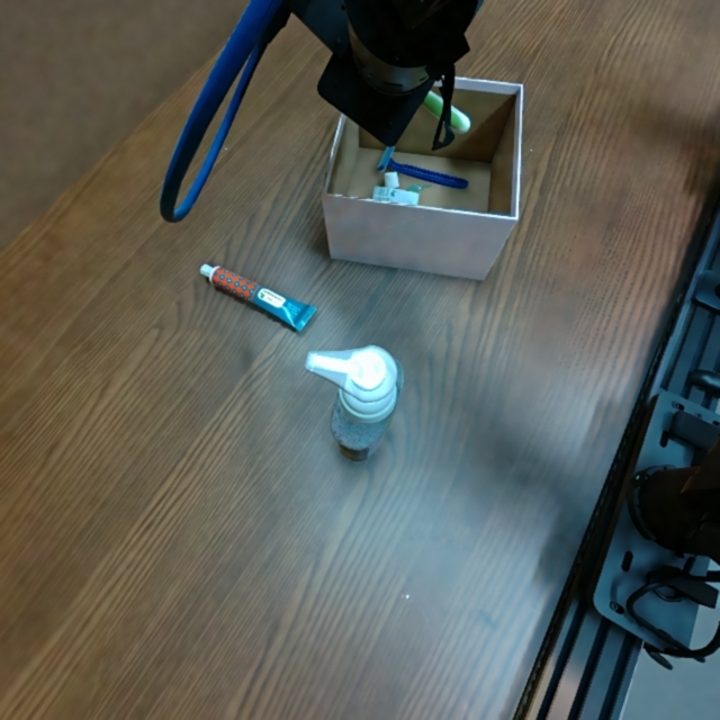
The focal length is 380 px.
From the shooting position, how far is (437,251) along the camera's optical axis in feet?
1.35

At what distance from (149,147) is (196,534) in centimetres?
50.9

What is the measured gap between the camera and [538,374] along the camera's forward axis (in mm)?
406

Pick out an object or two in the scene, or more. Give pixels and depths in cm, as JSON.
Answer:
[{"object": "blue razor", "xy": [459, 182], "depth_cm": 48.4}, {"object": "pump bottle", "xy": [351, 441], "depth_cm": 28.6}]

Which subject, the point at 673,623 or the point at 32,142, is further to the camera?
the point at 32,142

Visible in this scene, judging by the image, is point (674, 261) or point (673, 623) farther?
point (674, 261)

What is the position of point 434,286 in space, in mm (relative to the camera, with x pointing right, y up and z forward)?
(87, 86, 446)

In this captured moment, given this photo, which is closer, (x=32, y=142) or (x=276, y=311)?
(x=276, y=311)

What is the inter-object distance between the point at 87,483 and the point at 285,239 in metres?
0.34

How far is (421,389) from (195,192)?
0.883 feet

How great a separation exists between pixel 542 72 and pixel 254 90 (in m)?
0.43

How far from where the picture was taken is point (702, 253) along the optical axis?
0.43 m

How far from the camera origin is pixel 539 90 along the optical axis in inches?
21.93

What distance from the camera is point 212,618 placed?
1.094ft

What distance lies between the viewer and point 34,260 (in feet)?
1.53

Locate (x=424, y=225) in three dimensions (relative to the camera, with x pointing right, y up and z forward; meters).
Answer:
(0.064, 0.133, 0.377)

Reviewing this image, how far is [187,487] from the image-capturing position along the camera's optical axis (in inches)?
14.64

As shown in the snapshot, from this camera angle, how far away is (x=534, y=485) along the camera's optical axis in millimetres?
367
